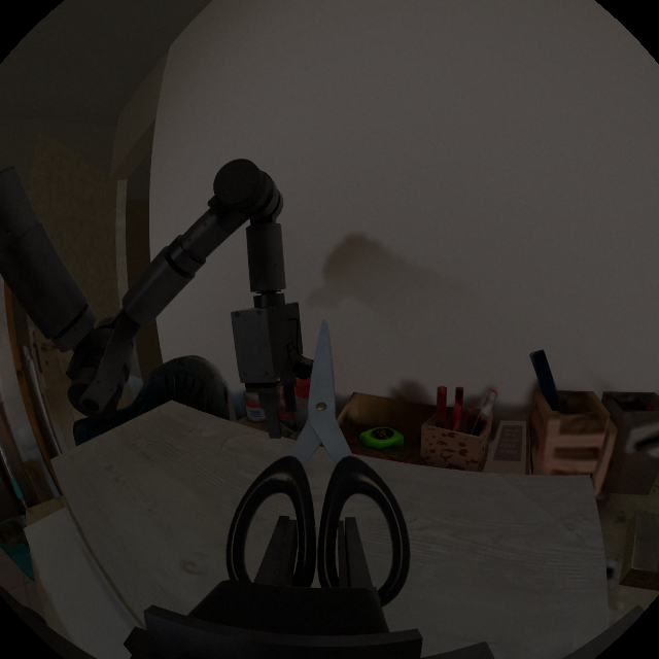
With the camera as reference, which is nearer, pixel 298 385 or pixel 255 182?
pixel 255 182

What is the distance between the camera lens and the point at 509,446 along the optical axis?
0.320m

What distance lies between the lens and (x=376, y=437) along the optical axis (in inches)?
18.14

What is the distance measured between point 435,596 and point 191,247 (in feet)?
1.417

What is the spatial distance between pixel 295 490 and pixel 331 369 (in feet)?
0.270

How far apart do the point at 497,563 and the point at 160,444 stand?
502 millimetres

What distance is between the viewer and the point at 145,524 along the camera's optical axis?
0.236 m

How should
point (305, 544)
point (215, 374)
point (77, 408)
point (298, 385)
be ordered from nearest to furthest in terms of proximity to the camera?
point (305, 544) < point (77, 408) < point (298, 385) < point (215, 374)

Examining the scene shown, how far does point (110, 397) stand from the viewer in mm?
282

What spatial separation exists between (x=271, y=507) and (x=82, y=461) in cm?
37.6

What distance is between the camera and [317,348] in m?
0.196

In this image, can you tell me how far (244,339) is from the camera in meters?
0.314

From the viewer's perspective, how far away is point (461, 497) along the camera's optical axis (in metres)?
0.246

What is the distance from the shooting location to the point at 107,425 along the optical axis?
761 millimetres

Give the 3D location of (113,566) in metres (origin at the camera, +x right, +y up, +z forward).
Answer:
(-0.219, -0.241, 0.166)

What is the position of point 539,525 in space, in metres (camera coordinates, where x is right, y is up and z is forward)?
(0.195, -0.182, 0.177)

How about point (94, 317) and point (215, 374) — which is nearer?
point (94, 317)
